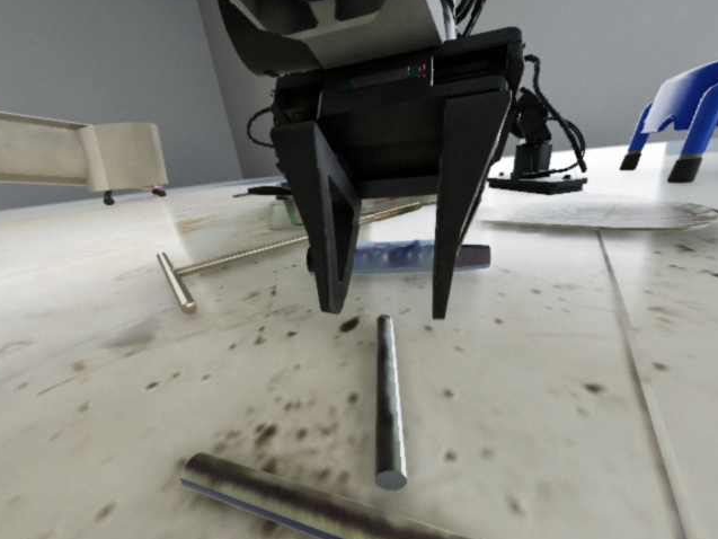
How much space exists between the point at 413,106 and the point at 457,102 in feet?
0.051

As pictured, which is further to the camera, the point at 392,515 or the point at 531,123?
the point at 531,123

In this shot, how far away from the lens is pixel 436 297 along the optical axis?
0.103 meters

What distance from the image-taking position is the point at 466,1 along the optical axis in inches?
5.82

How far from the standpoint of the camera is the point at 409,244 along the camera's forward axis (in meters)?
0.203

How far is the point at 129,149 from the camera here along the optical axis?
0.114 m

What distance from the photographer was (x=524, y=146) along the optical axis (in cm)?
51.3

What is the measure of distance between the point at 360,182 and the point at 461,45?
72 mm

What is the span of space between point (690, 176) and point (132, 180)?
2.362ft

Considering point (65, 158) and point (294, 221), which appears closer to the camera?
point (65, 158)

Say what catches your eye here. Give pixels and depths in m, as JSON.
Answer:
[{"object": "metal pin", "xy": [391, 461], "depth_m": 0.075}]

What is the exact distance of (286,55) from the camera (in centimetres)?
16.7

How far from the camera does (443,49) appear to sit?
100 millimetres

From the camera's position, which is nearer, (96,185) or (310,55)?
(96,185)

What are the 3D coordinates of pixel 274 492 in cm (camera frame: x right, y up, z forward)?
(-2.2, -5.9, 7.1)

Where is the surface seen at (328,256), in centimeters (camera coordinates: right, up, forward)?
(-1.2, 0.6, 11.4)

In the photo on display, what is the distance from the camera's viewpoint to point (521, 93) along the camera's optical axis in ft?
1.554

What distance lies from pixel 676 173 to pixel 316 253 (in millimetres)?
656
